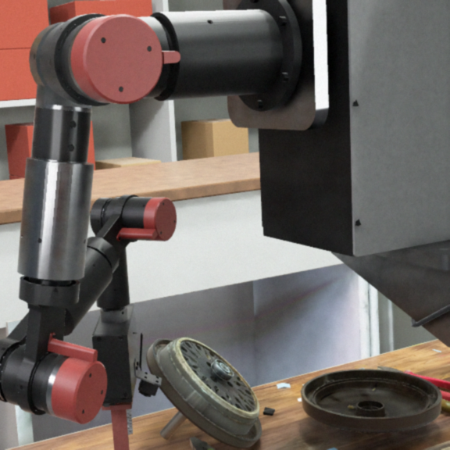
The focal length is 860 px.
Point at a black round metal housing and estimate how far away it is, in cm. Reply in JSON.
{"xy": [366, 391], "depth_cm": 137.0}
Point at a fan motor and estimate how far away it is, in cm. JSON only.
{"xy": [185, 383], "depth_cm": 120.9}
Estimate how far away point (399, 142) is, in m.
0.852
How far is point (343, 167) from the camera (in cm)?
84.2
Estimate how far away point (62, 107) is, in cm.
81.4
